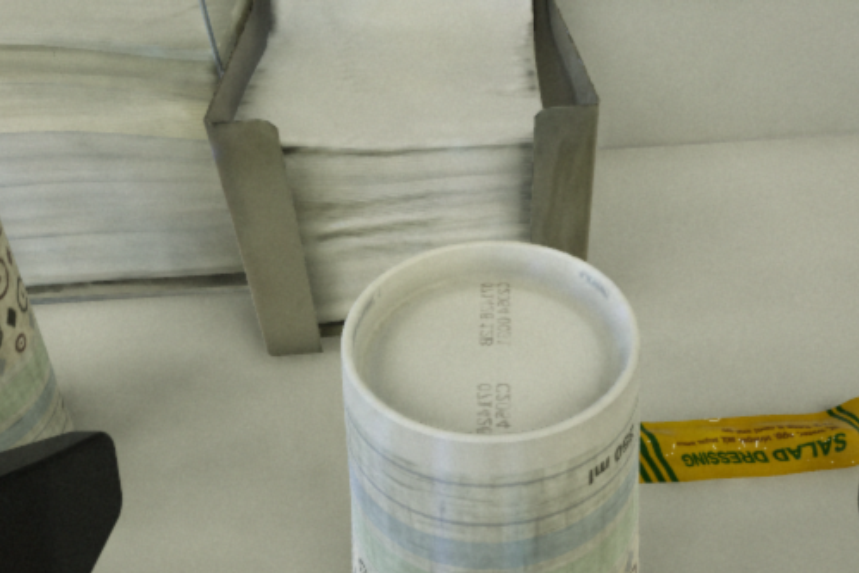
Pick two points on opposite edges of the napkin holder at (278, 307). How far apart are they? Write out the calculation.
Physical span ≈ 12.9 cm
Opposite edges: (233, 48), (305, 354)
Apparent span = sqrt((305 - 233)^2 + (354 - 48)^2) = 314 px
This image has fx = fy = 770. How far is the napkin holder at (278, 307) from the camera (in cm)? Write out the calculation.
Distance from the camera = focal length * physical span / apparent span = 770 * 12.9 / 314 = 31.6 cm
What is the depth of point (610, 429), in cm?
14.5
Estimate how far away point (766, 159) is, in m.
0.466
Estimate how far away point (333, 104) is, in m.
0.315
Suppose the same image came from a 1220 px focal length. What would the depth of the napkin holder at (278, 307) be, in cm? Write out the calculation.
Distance from the camera = focal length * physical span / apparent span = 1220 * 12.9 / 314 = 50.1 cm
